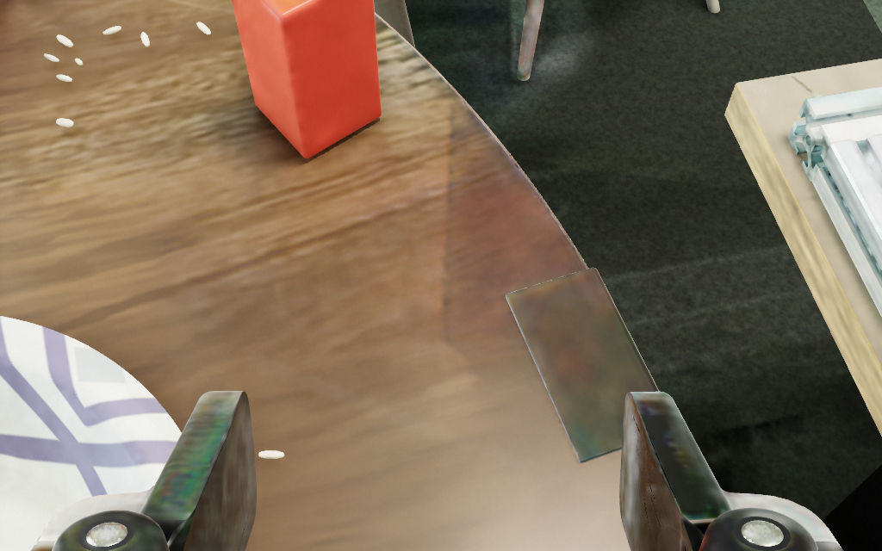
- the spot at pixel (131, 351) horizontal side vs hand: left
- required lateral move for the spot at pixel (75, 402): left
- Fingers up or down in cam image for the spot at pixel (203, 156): up
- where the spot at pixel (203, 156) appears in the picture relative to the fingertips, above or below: above
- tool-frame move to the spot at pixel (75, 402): left 3 inches / down 1 inch / forward 3 inches
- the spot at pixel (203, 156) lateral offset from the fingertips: left 3 inches
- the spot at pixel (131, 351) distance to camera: 11 inches
